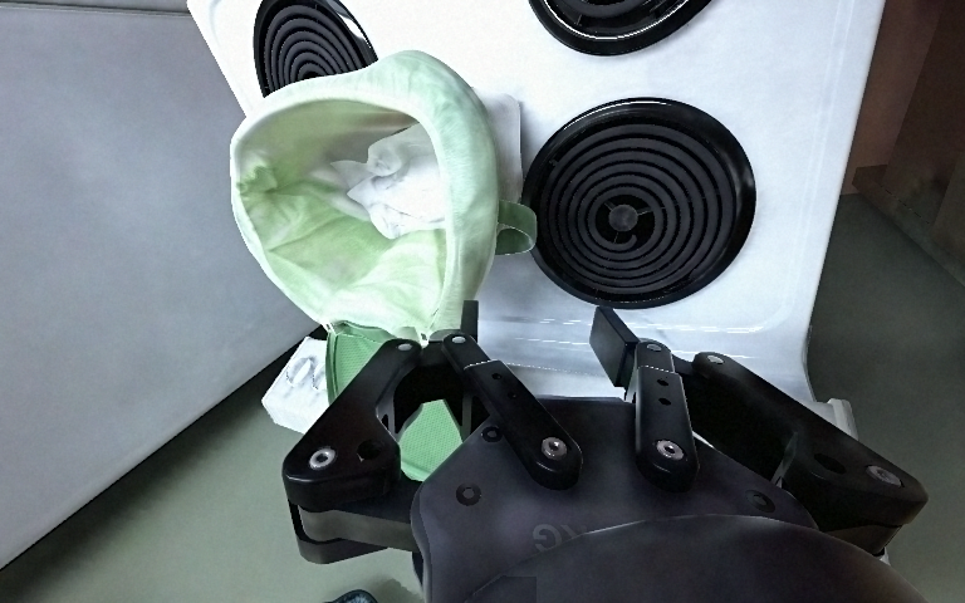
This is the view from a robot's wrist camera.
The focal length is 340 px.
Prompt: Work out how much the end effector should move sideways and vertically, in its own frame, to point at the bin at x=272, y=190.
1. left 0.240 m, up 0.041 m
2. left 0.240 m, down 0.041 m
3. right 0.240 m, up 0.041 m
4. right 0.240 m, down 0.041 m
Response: 1. left 0.240 m, up 0.041 m

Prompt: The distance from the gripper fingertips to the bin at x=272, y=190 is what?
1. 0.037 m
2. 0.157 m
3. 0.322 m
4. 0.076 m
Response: 3. 0.322 m

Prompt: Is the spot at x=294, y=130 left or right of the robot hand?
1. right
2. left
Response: 2. left

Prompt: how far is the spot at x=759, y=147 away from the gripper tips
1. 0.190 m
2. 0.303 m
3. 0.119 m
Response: 2. 0.303 m

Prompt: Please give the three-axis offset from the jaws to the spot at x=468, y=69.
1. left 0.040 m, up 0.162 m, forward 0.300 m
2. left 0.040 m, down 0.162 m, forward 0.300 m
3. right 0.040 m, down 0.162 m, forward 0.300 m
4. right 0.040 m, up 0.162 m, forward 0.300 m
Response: 1. left 0.040 m, up 0.162 m, forward 0.300 m

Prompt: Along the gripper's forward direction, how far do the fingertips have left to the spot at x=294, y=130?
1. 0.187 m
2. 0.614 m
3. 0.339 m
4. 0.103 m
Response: 1. 0.187 m

